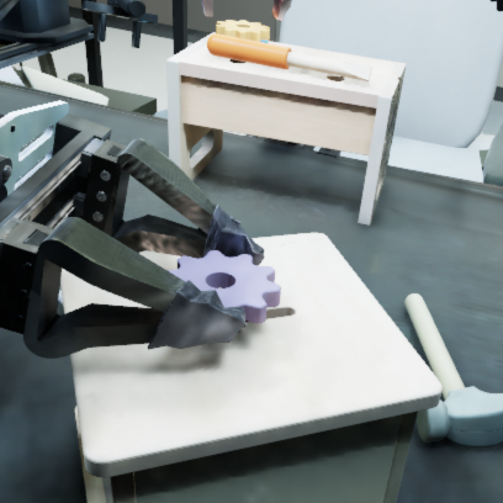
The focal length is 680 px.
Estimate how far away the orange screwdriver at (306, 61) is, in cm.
62.7
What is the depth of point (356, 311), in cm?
34.2
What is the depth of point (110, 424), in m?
0.259
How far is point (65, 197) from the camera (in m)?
0.325
